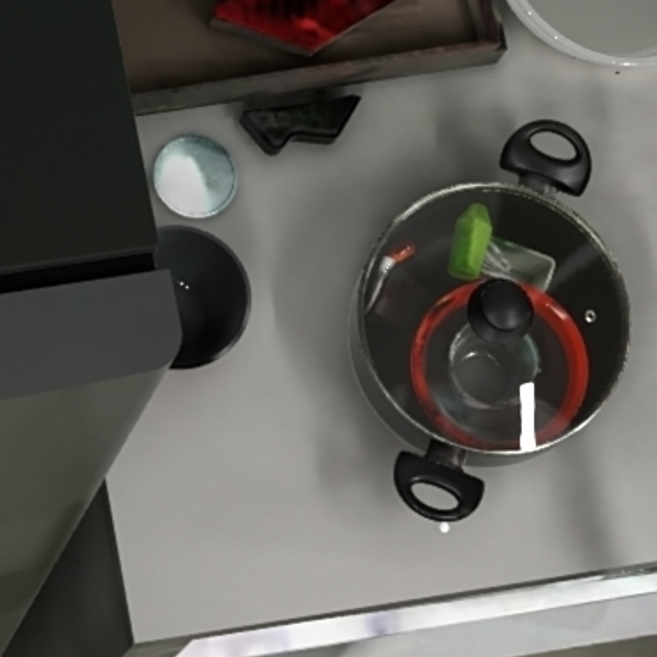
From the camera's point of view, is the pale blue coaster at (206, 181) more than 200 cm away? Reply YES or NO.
YES.
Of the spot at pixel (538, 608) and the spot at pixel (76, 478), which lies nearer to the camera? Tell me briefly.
Closer: the spot at pixel (76, 478)
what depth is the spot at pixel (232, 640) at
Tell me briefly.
Estimated at 387 cm.
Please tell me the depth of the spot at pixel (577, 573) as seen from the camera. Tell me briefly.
Close to 352 cm.
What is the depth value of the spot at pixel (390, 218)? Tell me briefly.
Estimated at 356 cm.
